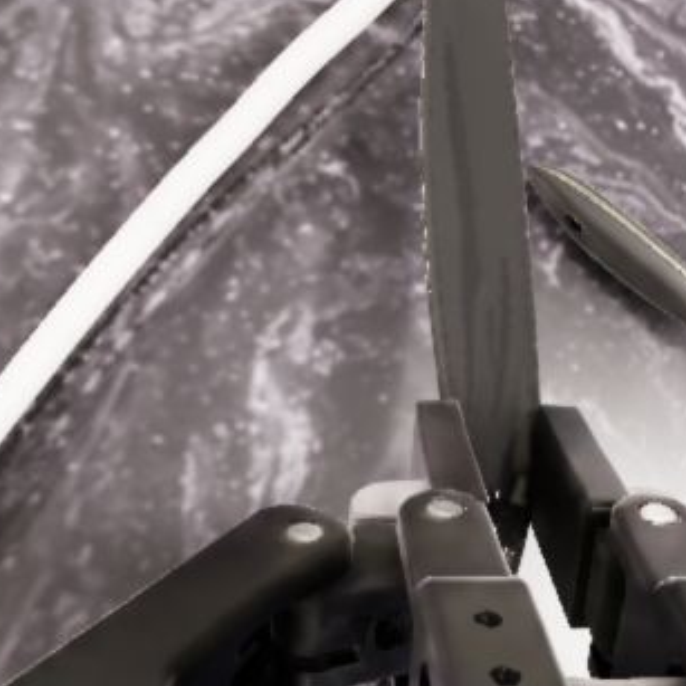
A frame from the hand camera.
distance from the dark utensil at (494, 206) to the point at (204, 41) is roughly 108 millimeters
The photo places the dark utensil at (494, 206) at a depth of 198 millimeters.
The distance between the lens and the point at (204, 41) is 266 millimeters.
From the look of it, the point at (273, 262) is 251 millimeters from the camera.
In this photo, of the point at (244, 204) and the point at (436, 83), the one closer to the camera is the point at (436, 83).
